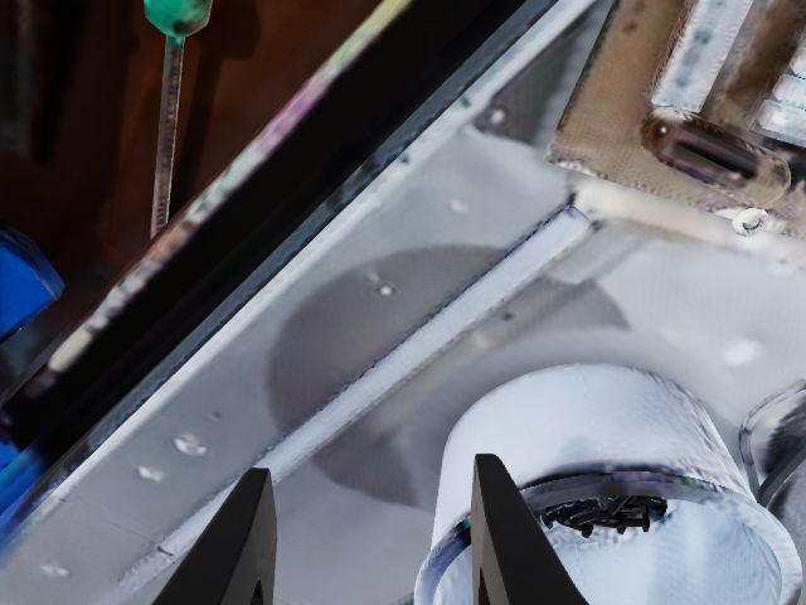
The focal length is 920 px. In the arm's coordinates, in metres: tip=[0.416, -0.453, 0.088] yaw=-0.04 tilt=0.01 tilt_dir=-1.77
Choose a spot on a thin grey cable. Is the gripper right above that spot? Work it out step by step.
Thin grey cable: pixel (757, 415)
Where the gripper would land: (385, 119)
Offset right in the picture ≈ 0.108 m
Offset up in the picture ≈ -0.091 m
Picture right, in the arm's axes = (cos(yaw), sin(yaw)) = (cos(-0.04), sin(-0.04)) = (0.999, -0.040)
Picture up, in the arm's axes = (-sin(yaw), cos(yaw)) = (0.040, 0.999)
Move = offset right × picture right + offset up × picture up = 0.108 × (0.999, -0.040) + (-0.091) × (0.040, 0.999) = (0.104, -0.095) m
Target = tip + move = (0.416, -0.453) + (0.104, -0.095) = (0.520, -0.548) m
Distance to move = √(0.104² + (-0.095)²) = 0.141 m
Lined up (within 0.02 m)? 0.141 ≥ 0.02, so no
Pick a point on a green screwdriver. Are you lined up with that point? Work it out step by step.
Green screwdriver: pixel (185, 23)
Where the gripper would land: (385, 119)
Offset right in the picture ≈ -0.044 m
Offset up in the picture ≈ 0.022 m
Picture right, in the arm's axes = (cos(yaw), sin(yaw)) = (cos(-0.04), sin(-0.04)) = (0.999, -0.040)
Picture up, in the arm's axes = (-sin(yaw), cos(yaw)) = (0.040, 0.999)
Move = offset right × picture right + offset up × picture up = -0.044 × (0.999, -0.040) + 0.022 × (0.040, 0.999) = (-0.043, 0.024) m
Target = tip + move = (0.416, -0.453) + (-0.043, 0.024) = (0.373, -0.429) m
Distance to move = √((-0.043)² + 0.024²) = 0.049 m
Lined up (within 0.02 m)? 0.049 ≥ 0.02, so no
